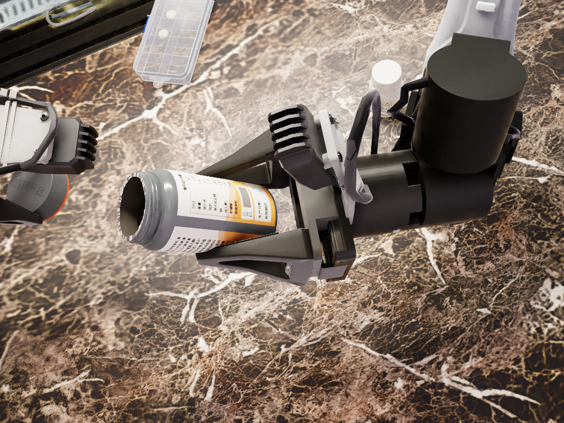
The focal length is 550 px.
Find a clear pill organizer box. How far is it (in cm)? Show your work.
Location: (174, 45)
Endpoints: (143, 31), (200, 48)
Span in pixels = sqrt((200 - 143)^2 + (48 - 31)^2) = 59 px
Actual span ≈ 6.8 cm
Distance from the camera = focal length * actual span / span in pixels = 550 * 6.8 / 59 = 63.4 cm
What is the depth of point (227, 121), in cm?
60.7
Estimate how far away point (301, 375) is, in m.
0.50
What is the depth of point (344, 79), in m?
0.60
